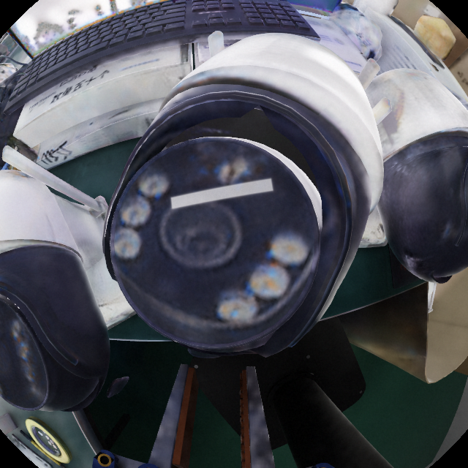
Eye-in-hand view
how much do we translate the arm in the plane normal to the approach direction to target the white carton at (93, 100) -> Left by 14.9 centimetres and up by 19.2 centimetres.
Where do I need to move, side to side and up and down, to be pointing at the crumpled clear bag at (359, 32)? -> Right by 19.4 centimetres and up by 33.1 centimetres.
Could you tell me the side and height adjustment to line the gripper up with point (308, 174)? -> Right by 3.9 centimetres and up by 10.2 centimetres.
